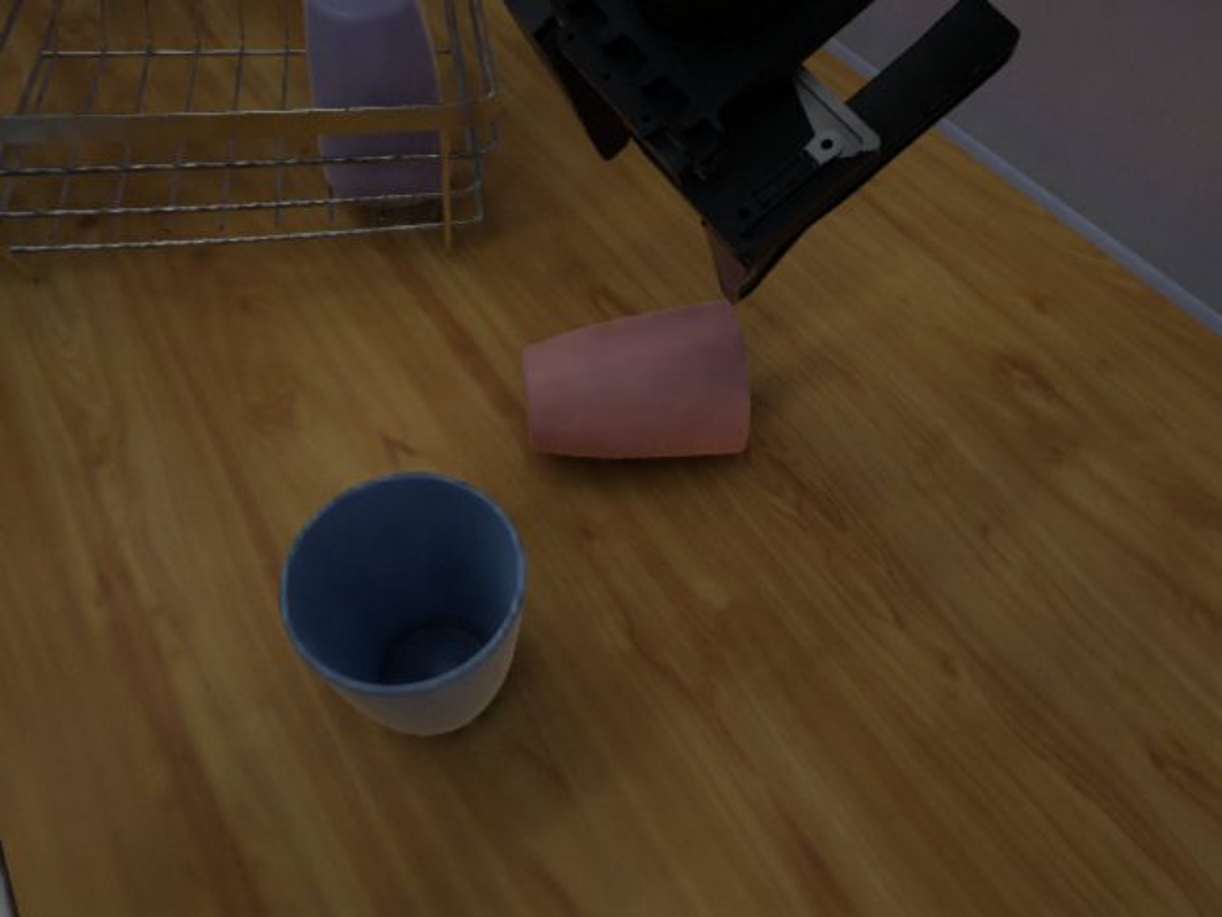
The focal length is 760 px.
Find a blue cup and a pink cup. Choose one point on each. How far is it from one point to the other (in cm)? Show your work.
Blue cup: pixel (396, 577), depth ≈ 31.6 cm
Pink cup: pixel (669, 398), depth ≈ 35.5 cm
Offset across the image ≈ 14.1 cm
Depth offset = 35.5 − 31.6 = 3.9 cm
Total distance = √(offset across the image² + depth offset²) = √(14.1² + 3.9²) = 14.6 cm
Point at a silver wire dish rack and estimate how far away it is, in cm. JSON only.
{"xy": [121, 130], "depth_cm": 35.5}
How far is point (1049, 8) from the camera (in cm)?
54.5
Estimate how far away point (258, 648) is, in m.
0.335
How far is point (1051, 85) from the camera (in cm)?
56.6
